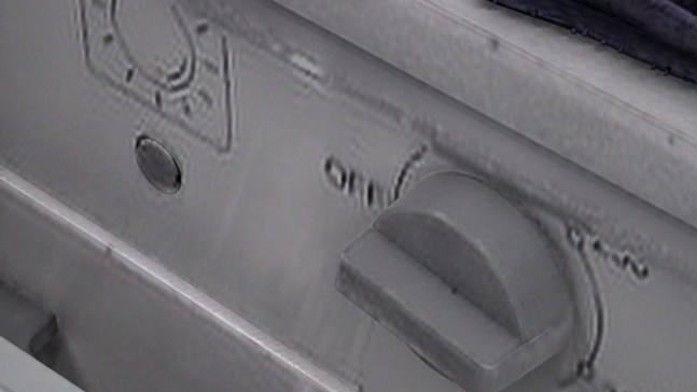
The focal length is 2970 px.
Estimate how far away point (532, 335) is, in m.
0.541
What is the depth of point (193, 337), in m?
0.642
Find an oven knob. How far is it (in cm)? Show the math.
Pixel: (506, 304)
Edges: (384, 210), (556, 353)
Size in pixels = √((556 − 384)² + (353 − 210)²) = 224 px
Physical size ≈ 4.1 cm
Depth = focal length × physical size / size in pixels = 2970 × 4.1 / 224 = 54.4 cm
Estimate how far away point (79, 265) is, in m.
0.660
